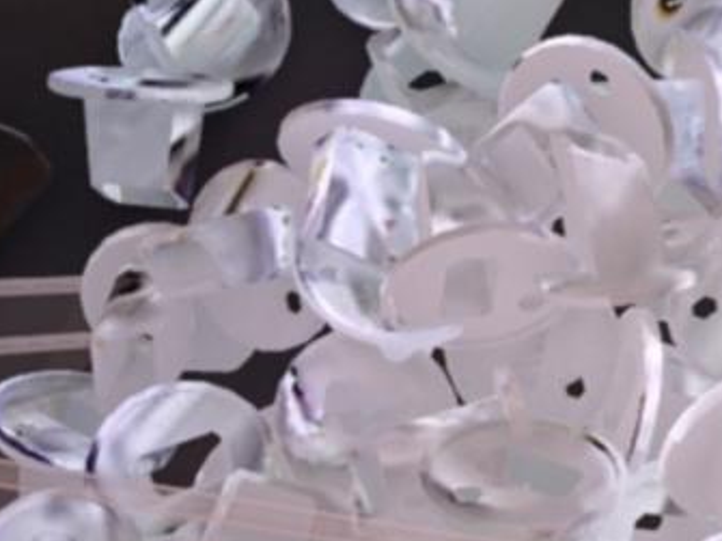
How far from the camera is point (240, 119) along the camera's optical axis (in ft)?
1.858

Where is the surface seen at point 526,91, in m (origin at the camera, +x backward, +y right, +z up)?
(-0.508, 0.028, 0.031)

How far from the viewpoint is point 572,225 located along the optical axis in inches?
19.30

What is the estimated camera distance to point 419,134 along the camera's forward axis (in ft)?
1.657

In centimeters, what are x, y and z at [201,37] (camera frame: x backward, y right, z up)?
(-56.0, -3.0, 4.3)

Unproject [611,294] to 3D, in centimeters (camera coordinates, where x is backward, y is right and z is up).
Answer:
(-47.7, 4.0, -0.4)

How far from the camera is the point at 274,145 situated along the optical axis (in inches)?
22.15

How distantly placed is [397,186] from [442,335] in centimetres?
2.8

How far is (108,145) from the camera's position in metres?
0.552

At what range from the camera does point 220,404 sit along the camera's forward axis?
50.4 centimetres

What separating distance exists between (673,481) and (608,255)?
1.49 inches

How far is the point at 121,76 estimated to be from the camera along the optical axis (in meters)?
0.562

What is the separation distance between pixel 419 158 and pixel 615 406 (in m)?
0.054

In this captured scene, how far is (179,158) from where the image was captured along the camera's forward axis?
1.805 feet

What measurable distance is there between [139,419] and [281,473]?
25mm

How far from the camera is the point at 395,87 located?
1.760 feet
